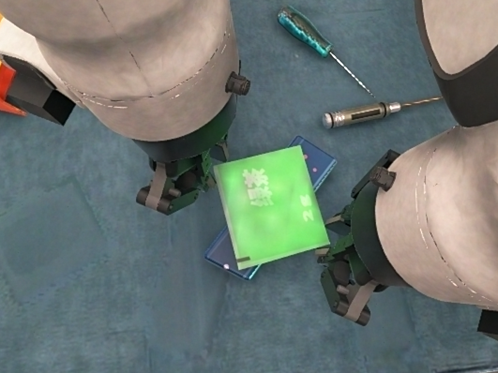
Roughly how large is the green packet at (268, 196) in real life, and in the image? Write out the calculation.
Physical size: about 9.7 cm
Opposite edges: (258, 155), (284, 256)
Size in the image = sqrt((284 - 258)^2 + (256 - 155)^2) = 104 px
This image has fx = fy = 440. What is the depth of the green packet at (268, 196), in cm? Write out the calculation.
Distance from the camera = focal length * physical size / size in the image = 440 * 9.7 / 104 = 41.0 cm
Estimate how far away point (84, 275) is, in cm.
45.4
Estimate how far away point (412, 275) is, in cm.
21.7
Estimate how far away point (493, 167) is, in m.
0.15
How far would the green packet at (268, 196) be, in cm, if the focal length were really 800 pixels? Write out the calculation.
Distance from the camera = focal length * physical size / size in the image = 800 * 9.7 / 104 = 74.6 cm
